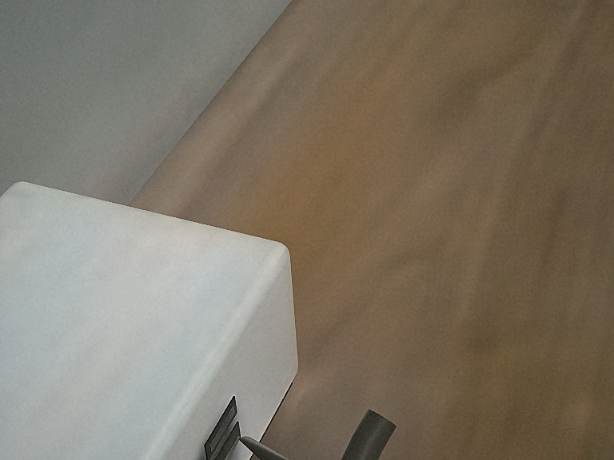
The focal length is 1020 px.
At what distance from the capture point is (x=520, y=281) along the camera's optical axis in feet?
0.91

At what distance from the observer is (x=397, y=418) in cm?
24.4

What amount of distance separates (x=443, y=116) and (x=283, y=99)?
5.3cm

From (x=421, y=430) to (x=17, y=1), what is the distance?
145 millimetres

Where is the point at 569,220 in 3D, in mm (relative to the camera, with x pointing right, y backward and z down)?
(75, -294, -3)

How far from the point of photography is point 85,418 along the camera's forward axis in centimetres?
18.8

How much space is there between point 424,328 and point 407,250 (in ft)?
0.10

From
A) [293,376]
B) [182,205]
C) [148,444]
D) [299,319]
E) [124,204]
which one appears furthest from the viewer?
[124,204]

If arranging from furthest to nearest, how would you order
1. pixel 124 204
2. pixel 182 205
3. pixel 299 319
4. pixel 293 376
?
pixel 124 204 → pixel 182 205 → pixel 299 319 → pixel 293 376

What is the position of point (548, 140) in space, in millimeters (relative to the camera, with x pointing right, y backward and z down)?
(76, -321, -28)

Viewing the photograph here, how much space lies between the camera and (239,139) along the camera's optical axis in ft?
1.06

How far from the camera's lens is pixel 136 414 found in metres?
0.19

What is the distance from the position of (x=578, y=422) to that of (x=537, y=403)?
10mm

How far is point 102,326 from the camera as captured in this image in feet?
0.67

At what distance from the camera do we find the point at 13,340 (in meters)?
0.20

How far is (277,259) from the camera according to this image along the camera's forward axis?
0.715ft

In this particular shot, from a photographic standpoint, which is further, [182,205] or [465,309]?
[182,205]

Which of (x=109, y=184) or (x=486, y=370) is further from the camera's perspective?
(x=109, y=184)

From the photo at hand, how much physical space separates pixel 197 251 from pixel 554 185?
0.429ft

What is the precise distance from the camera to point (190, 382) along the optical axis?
193mm

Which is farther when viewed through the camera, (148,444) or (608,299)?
(608,299)

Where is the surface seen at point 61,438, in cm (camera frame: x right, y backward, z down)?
(-4.4, -18.5, 3.8)
